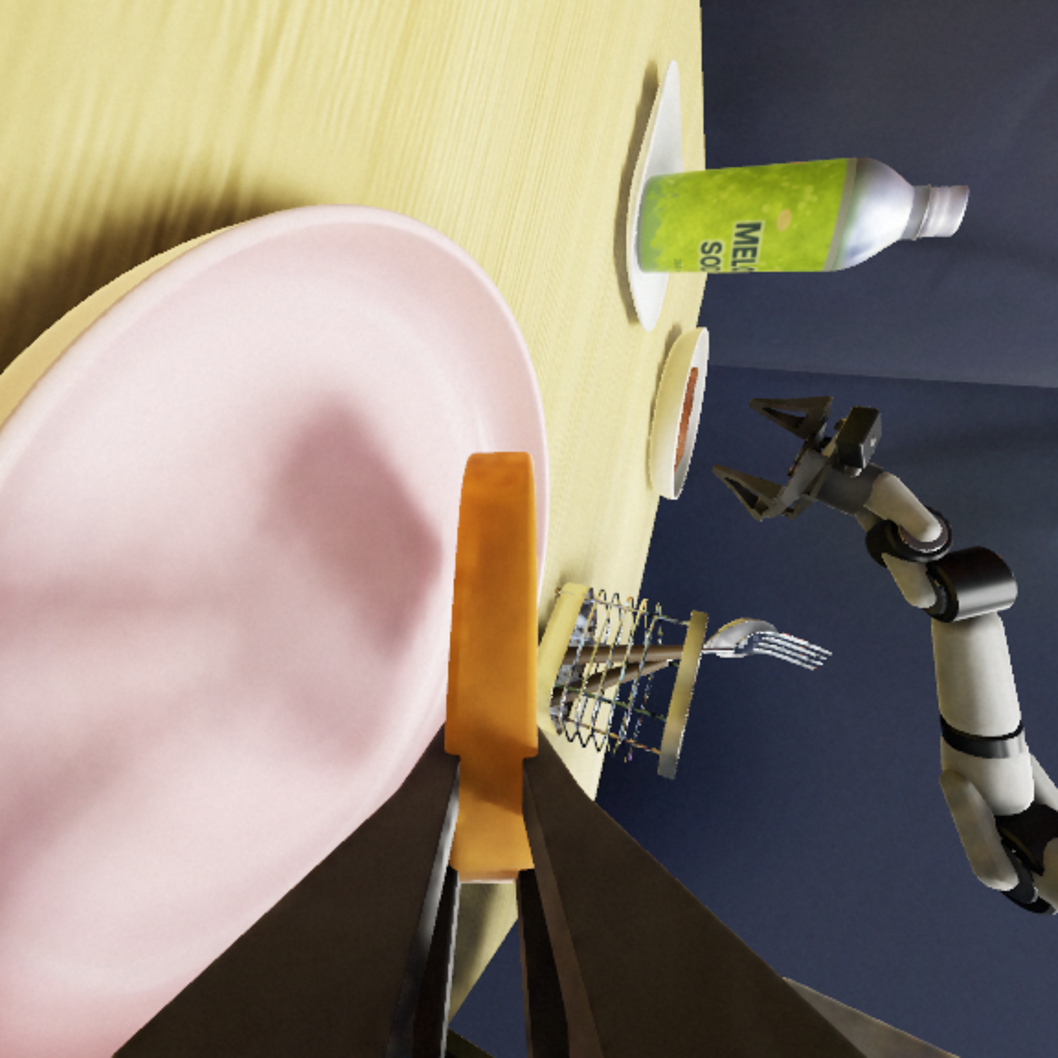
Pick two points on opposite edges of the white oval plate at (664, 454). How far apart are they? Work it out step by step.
Real span ~ 18.7 cm
Edges: (663, 495), (691, 328)
Span in pixels = sqrt((691 - 663)**2 + (495 - 328)**2) = 169 px
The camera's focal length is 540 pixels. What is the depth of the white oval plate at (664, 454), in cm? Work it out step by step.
Depth = focal length * real span / span in pixels = 540 * 18.7 / 169 = 59.8 cm
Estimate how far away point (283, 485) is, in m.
0.132
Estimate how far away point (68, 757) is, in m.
0.098
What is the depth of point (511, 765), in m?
0.086
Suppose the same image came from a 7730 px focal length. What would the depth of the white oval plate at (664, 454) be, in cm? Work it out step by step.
Depth = focal length * real span / span in pixels = 7730 * 18.7 / 169 = 855.3 cm
